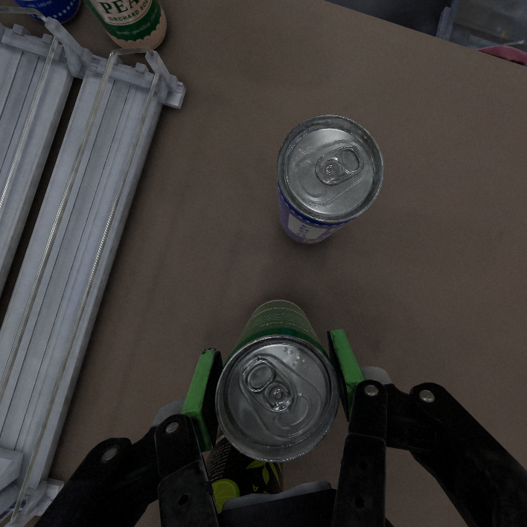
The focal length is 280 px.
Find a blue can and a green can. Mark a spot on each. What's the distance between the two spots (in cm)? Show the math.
Blue can: at (330, 176), depth: about 13.5 cm
Green can: at (294, 369), depth: about 11.9 cm
Difference in the image plane: about 8.8 cm
Depth difference = 13.5 - 11.9 = 1.6 cm
Total distance = sqrt(difference in the image plane^2 + depth difference^2) = sqrt(8.8^2 + 1.6^2) = 8.9 cm
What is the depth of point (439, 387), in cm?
10.1
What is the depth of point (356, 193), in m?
0.136
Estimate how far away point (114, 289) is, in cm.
24.8
